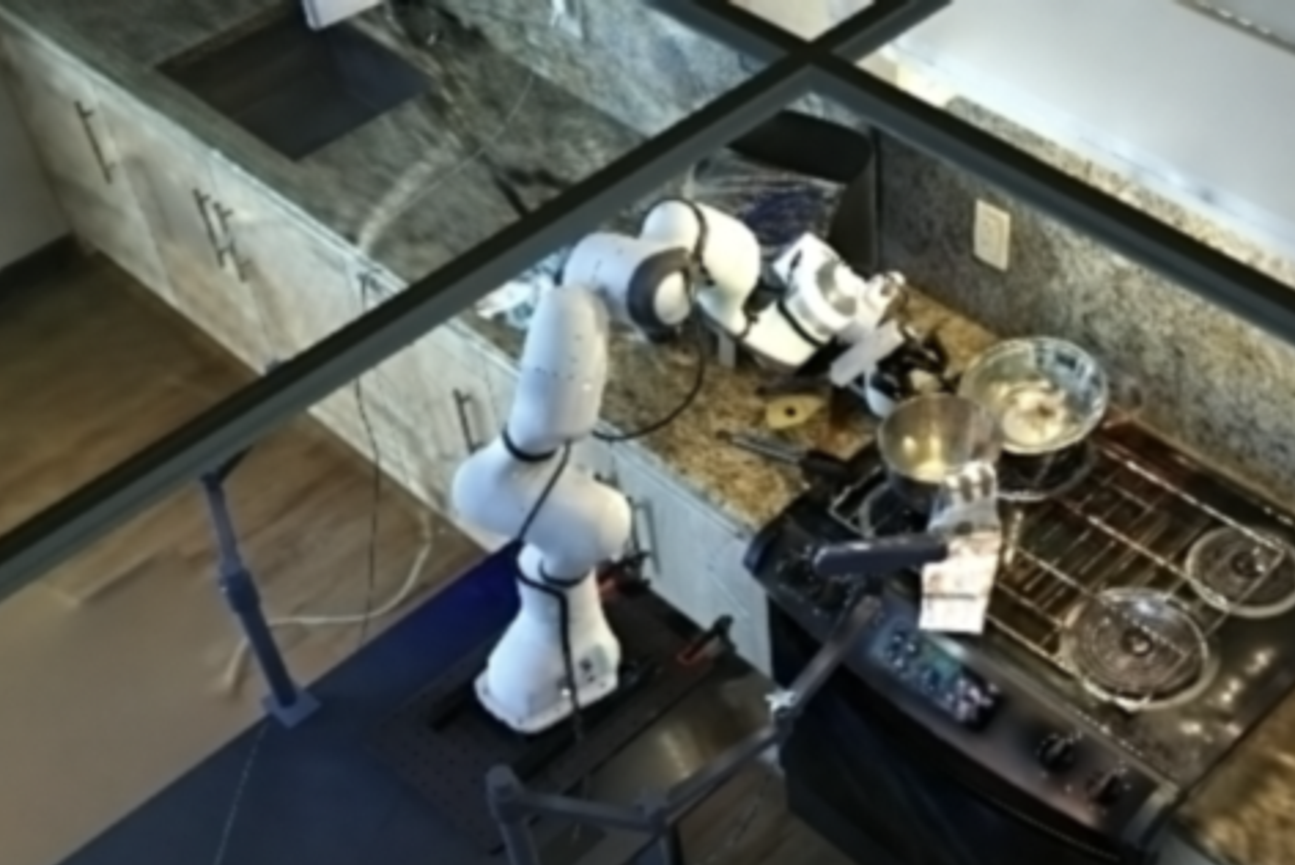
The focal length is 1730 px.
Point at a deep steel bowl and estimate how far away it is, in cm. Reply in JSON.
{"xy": [947, 424], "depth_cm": 277.7}
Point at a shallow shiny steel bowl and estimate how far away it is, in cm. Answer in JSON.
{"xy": [1057, 391], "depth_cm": 287.1}
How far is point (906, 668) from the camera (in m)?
2.622
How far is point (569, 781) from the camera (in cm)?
252.3
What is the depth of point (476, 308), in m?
3.142
